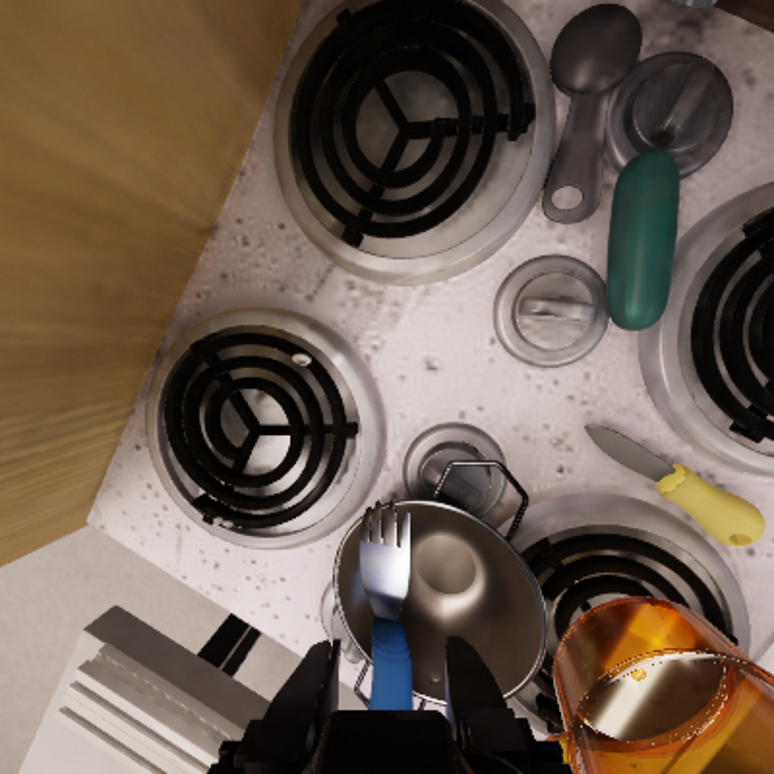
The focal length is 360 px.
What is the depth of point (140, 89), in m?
0.129
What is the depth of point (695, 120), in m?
0.151
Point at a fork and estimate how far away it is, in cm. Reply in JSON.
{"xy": [393, 678], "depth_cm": 15.9}
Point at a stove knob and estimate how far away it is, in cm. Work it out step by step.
Location: (554, 300)
Edge pixels: (552, 270), (552, 350)
Apparent size = 350 - 270 = 80 px
Real size ≈ 3.6 cm
Distance = focal length * real size / apparent size = 360 * 3.6 / 80 = 16.2 cm
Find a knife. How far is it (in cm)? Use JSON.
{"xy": [709, 509], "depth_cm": 15.9}
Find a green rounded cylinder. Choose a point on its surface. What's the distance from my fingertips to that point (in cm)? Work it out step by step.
Where the fingertips would meet: pixel (392, 659), depth ≈ 14.4 cm
Green rounded cylinder: pixel (639, 188), depth ≈ 14.6 cm
Ahead = object depth - fingertip depth = 14.6 - 14.4 = 0.2 cm
Right of the fingertips ≈ 10.1 cm
Down from the fingertips ≈ -19.1 cm
Straight-line distance = sqrt(ahead^2 + right^2 + down^2) = sqrt(0.2^2 + 10.1^2 + (-19.1)^2) = 21.6 cm
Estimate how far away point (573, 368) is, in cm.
17.8
